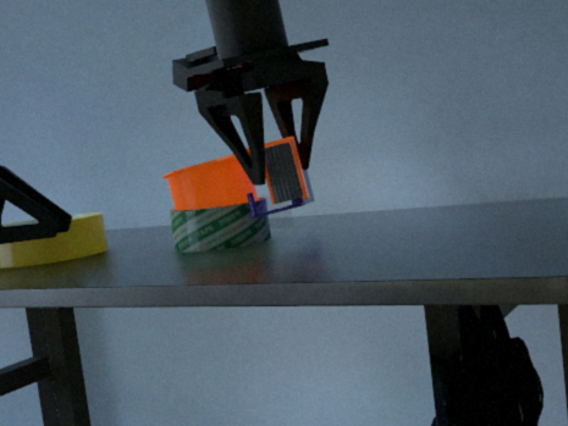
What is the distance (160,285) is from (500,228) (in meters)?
0.258

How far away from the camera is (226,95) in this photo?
23.97 inches

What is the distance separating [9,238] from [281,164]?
0.708ft

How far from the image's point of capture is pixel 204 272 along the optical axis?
1.835 ft

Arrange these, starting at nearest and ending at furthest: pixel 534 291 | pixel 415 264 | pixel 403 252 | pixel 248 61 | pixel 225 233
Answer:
1. pixel 534 291
2. pixel 415 264
3. pixel 403 252
4. pixel 248 61
5. pixel 225 233

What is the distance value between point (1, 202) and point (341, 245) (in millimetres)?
302

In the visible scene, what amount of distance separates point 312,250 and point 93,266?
0.649 feet

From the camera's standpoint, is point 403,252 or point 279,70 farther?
point 279,70

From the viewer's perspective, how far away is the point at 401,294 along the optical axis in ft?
1.434

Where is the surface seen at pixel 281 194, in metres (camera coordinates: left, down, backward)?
(0.002, -0.015, -0.640)

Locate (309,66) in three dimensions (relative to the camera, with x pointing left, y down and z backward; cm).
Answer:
(-2.1, -11.7, -63.5)

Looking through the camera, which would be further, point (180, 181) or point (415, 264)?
point (180, 181)

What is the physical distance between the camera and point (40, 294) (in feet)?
1.913

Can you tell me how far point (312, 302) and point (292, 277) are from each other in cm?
2.9

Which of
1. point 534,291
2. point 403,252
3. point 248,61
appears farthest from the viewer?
point 248,61

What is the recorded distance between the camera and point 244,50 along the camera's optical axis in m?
0.612

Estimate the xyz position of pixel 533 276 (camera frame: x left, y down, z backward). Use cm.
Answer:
(-12.7, 3.2, -40.0)

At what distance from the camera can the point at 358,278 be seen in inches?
17.99

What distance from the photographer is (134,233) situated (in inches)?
37.91

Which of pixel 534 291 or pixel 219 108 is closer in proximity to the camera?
pixel 534 291

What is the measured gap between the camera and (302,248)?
0.627 metres

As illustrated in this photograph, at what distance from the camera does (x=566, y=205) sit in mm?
697

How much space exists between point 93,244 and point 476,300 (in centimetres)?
45.8
